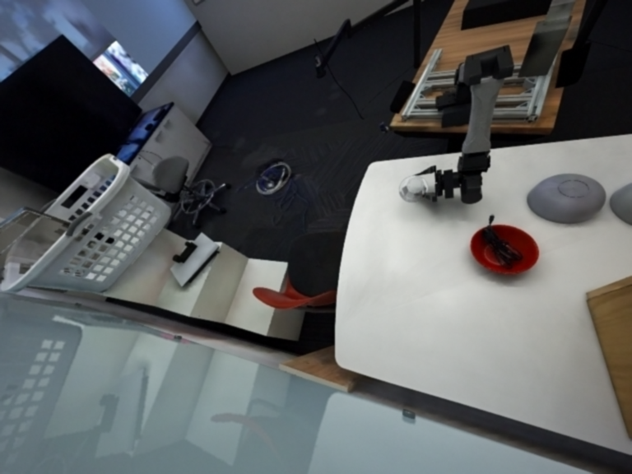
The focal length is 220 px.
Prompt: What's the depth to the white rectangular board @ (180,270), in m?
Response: Approximately 1.286 metres.

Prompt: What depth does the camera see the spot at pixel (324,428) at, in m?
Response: Looks like 0.298 metres.

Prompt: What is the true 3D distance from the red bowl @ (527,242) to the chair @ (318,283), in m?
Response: Just about 0.879 metres.

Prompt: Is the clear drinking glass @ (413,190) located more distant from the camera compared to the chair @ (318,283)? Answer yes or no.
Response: no

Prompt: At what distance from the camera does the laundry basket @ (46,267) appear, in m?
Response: I'd estimate 0.873 metres.

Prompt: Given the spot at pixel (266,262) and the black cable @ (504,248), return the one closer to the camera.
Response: The nearer one is the black cable @ (504,248).

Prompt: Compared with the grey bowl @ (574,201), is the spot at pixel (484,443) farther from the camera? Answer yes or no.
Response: no

